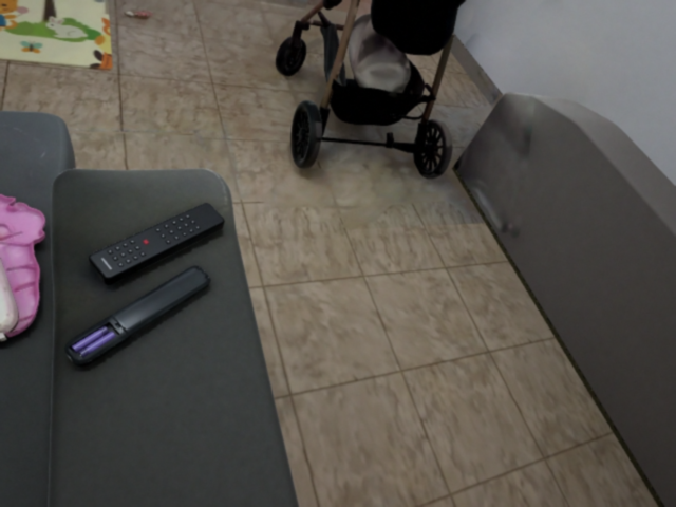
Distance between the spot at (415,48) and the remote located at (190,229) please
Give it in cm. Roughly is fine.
approx. 120 cm

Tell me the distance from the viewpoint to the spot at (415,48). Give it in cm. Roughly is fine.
approx. 153 cm

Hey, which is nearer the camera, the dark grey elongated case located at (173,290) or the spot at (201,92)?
the dark grey elongated case located at (173,290)

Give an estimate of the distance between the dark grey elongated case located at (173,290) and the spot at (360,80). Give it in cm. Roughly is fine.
approx. 136 cm

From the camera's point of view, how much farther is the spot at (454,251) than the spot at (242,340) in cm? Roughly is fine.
approx. 113 cm

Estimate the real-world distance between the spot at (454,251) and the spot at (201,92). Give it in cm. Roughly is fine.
approx. 125 cm

